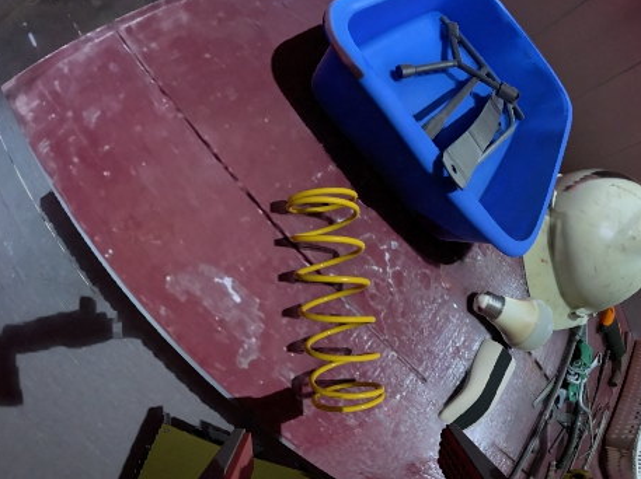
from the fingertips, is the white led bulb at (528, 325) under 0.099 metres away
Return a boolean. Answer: False
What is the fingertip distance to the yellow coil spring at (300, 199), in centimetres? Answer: 14.7
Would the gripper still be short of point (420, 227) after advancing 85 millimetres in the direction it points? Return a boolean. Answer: True
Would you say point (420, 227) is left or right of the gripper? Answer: right
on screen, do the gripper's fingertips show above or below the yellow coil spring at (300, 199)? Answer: Below
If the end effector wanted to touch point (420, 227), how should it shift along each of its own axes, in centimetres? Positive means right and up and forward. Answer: 7.8, 11.0, 16.4
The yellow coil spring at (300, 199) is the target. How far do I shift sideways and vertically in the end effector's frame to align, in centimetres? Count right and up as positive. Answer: -2.6, 12.5
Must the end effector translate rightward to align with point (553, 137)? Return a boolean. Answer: True
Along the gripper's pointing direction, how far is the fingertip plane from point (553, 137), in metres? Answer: 0.193
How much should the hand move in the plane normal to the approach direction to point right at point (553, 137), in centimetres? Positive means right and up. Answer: 26.9, 21.7
